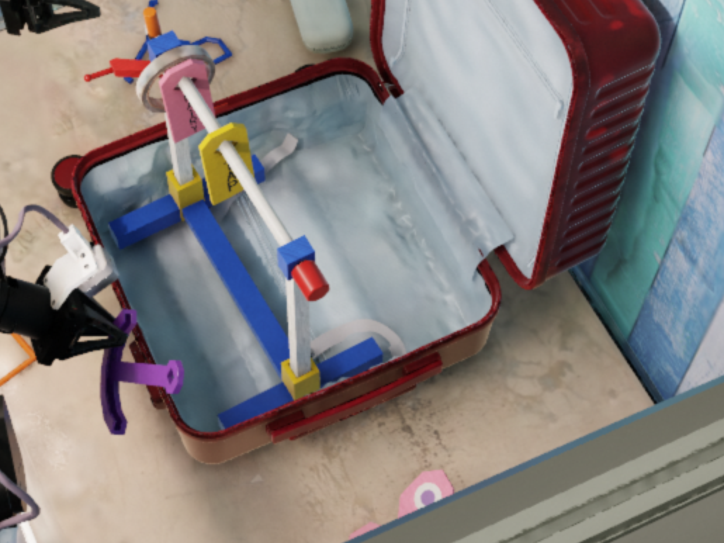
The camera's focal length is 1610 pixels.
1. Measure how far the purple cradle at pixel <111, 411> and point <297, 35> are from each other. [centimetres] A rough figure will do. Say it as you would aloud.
Sixty-eight centimetres
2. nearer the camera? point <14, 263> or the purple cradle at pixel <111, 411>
The purple cradle at pixel <111, 411>
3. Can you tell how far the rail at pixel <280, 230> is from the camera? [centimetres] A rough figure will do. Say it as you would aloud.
One hundred sixty-four centimetres
